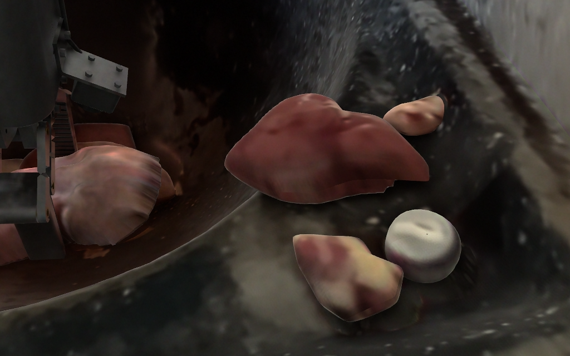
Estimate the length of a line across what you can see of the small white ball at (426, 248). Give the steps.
Real size ≈ 2.8 cm
Opposite edges: (388, 229), (456, 263)
Apparent size = √((456 - 388)² + (263 - 229)²) = 76 px
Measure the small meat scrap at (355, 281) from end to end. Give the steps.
Real size ≈ 4.5 cm
Opposite edges: (292, 239), (391, 306)
Apparent size = √((391 - 292)² + (306 - 239)²) = 120 px
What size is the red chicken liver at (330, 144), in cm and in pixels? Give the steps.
Real size ≈ 8.0 cm
Opposite edges: (224, 163), (399, 133)
Apparent size = √((399 - 224)² + (163 - 133)²) = 178 px
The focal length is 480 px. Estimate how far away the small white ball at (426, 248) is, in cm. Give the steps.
Distance from the camera = focal length · real size / apparent size = 480 · 2.8 / 76 = 17.7 cm
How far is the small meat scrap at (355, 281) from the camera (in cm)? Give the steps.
Distance from the camera = focal length · real size / apparent size = 480 · 4.5 / 120 = 18.0 cm
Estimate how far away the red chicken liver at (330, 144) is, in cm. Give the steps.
Distance from the camera = focal length · real size / apparent size = 480 · 8.0 / 178 = 21.6 cm
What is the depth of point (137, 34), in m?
0.514
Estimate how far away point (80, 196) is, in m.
0.309
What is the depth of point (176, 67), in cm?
51.2
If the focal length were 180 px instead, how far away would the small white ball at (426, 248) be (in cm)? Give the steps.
Distance from the camera = focal length · real size / apparent size = 180 · 2.8 / 76 = 6.6 cm
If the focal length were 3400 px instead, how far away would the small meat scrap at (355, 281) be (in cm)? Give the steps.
Distance from the camera = focal length · real size / apparent size = 3400 · 4.5 / 120 = 127.5 cm
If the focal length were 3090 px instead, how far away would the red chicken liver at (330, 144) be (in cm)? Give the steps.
Distance from the camera = focal length · real size / apparent size = 3090 · 8.0 / 178 = 138.9 cm
